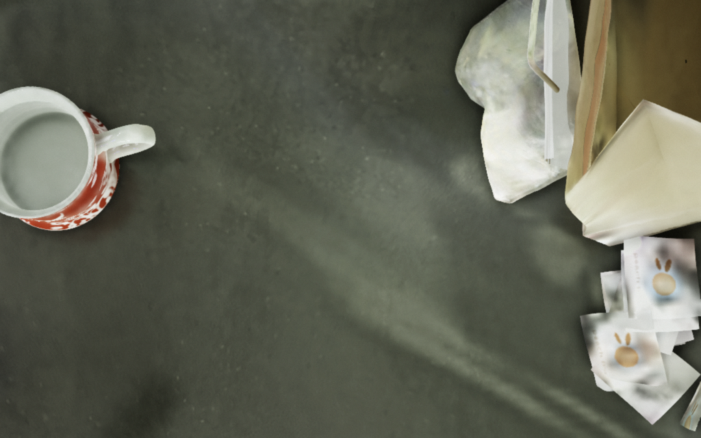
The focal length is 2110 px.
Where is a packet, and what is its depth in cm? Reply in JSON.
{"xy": [665, 270], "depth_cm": 149.6}
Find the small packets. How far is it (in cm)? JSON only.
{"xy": [638, 397], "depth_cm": 150.1}
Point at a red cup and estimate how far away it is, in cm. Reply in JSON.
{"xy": [43, 139], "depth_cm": 154.7}
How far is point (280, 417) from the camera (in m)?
1.523
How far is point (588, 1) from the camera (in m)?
1.533
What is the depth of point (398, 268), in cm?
152.6
